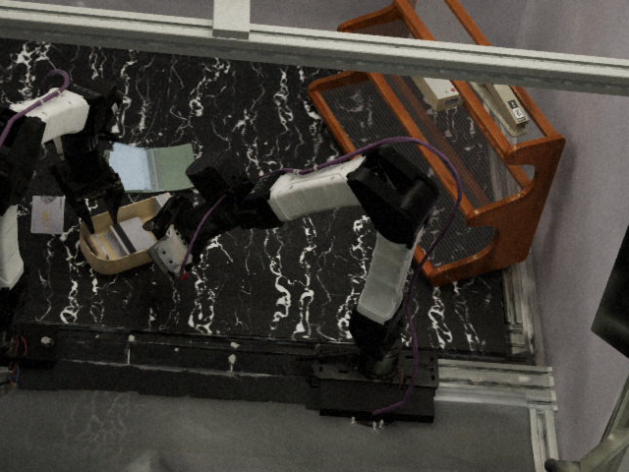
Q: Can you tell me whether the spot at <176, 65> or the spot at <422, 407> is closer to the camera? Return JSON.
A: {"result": "spot at <422, 407>"}
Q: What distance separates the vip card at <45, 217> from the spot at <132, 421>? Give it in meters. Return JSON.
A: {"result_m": 0.44}
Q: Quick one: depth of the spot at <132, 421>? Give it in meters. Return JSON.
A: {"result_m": 2.72}
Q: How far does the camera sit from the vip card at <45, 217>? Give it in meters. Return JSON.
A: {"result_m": 2.97}
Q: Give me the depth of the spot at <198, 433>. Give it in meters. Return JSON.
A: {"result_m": 2.72}
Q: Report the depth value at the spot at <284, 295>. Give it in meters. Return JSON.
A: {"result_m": 2.92}
